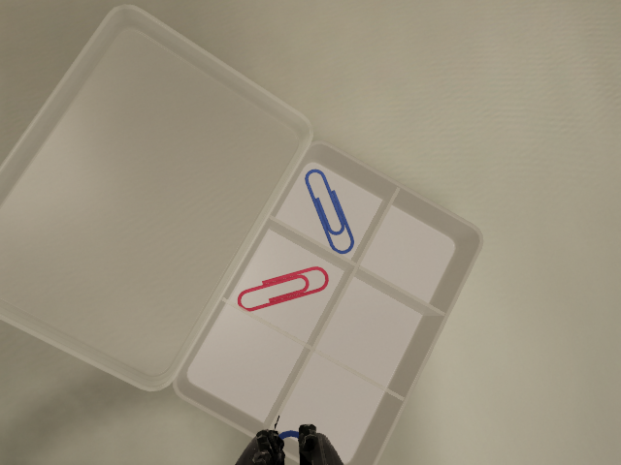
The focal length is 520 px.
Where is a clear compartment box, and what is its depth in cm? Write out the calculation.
Pixel: (94, 272)
Edge pixels: (19, 138), (434, 345)
Apparent size = √((434 - 19)² + (345 - 138)²) = 464 px
True size ≈ 12.3 cm
Depth = focal length × true size / apparent size = 520 × 12.3 / 464 = 13.8 cm
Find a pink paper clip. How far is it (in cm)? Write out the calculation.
Pixel: (293, 277)
Edge pixels: (237, 301), (327, 275)
Apparent size = √((327 - 237)² + (301 - 275)²) = 94 px
True size ≈ 2.8 cm
Depth = focal length × true size / apparent size = 520 × 2.8 / 94 = 15.5 cm
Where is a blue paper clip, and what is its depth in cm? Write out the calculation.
Pixel: (343, 219)
Edge pixels: (313, 169), (346, 252)
Apparent size = √((346 - 313)² + (252 - 169)²) = 89 px
True size ≈ 2.8 cm
Depth = focal length × true size / apparent size = 520 × 2.8 / 89 = 16.4 cm
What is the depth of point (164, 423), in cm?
14.8
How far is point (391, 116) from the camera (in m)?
0.17
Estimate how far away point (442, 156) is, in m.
0.17
